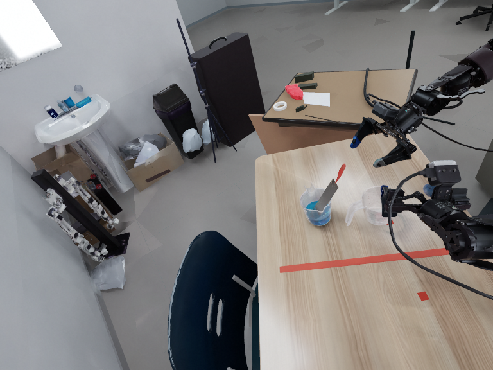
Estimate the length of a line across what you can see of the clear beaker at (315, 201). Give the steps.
True span: about 11.6 cm
Edges: (314, 225), (316, 187)
Apparent span = sqrt((316 - 314)^2 + (225 - 187)^2) = 38 px
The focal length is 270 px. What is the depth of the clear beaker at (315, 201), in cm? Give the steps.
Distance = focal length * true span / apparent span = 270 * 11.6 / 38 = 82.4 cm
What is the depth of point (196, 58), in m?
2.066
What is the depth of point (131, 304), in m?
1.648
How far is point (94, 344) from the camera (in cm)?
125.5
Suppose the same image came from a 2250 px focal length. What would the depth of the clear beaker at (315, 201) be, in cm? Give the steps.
Distance = focal length * true span / apparent span = 2250 * 11.6 / 38 = 686.8 cm
